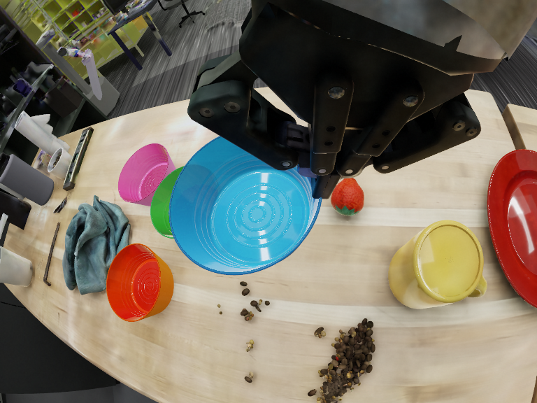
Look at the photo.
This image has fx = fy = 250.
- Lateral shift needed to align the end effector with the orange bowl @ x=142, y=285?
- From here, 24.3 centimetres to the left.
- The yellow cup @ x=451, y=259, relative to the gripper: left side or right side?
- right
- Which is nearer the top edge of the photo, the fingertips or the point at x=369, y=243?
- The fingertips are closer to the top edge than the point at x=369, y=243.
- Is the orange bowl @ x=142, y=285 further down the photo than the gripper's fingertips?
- Yes.
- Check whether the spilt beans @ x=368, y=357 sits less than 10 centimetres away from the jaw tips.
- No
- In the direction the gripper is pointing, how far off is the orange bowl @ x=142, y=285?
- Something like 23.2 centimetres.
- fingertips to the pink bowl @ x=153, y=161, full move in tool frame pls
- It's 26.2 centimetres to the left, 17.0 centimetres up and 23.6 centimetres forward.
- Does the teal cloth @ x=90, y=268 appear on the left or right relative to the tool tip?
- Left!
